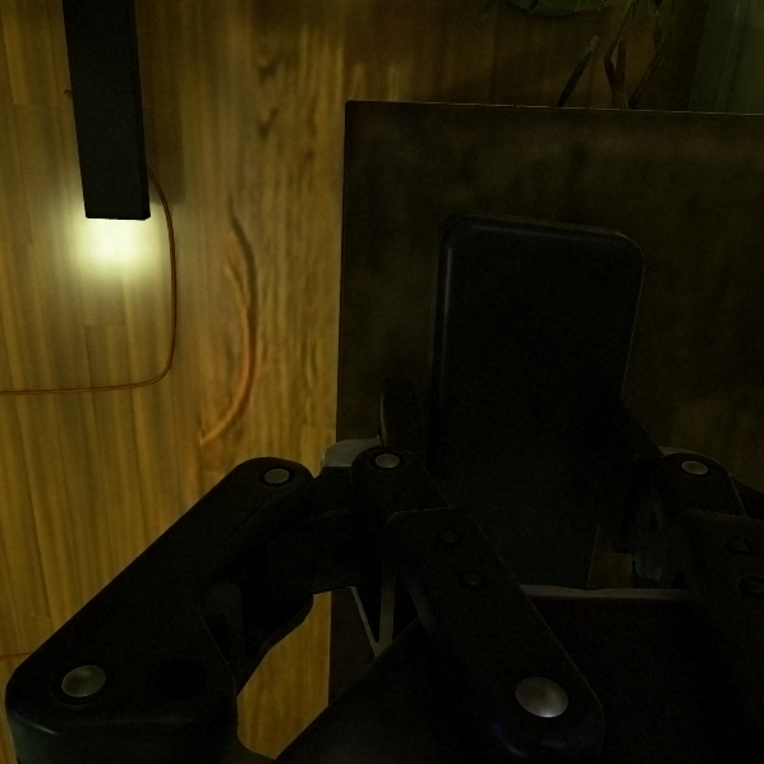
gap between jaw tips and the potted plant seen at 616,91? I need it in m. 0.374 metres
